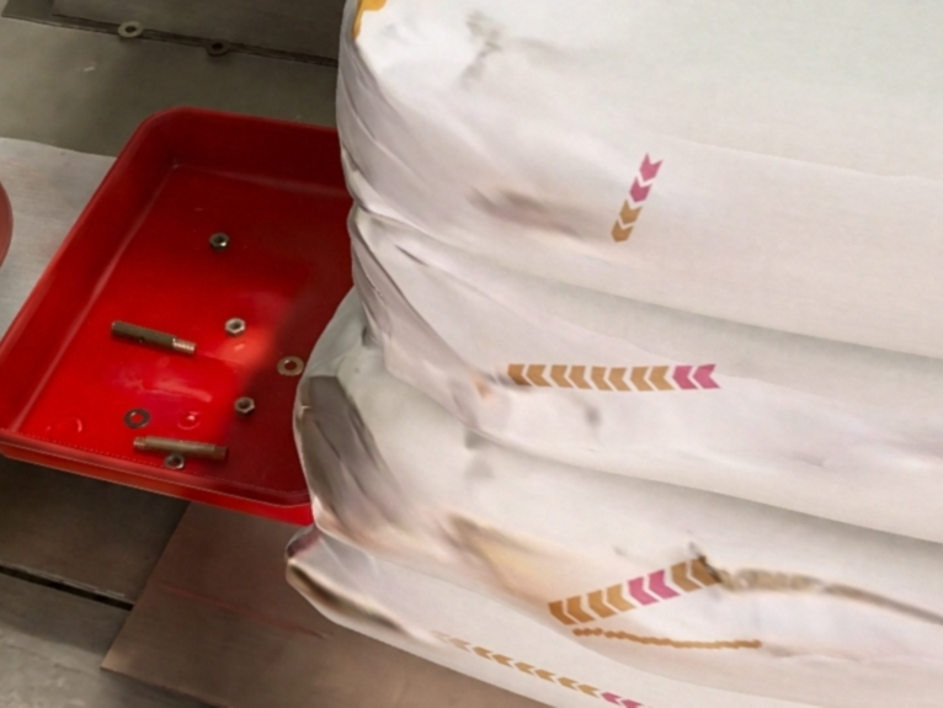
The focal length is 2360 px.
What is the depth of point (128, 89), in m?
1.90
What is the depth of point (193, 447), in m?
1.44
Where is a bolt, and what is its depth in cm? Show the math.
Position in the image: (163, 445)
Endpoints: (133, 442), (228, 454)
Size in pixels = sqrt((228 - 133)^2 + (454 - 442)^2) = 96 px
Physical size: about 6.1 cm
Depth = focal length * physical size / size in pixels = 2360 * 6.1 / 96 = 150.0 cm
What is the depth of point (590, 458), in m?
1.18
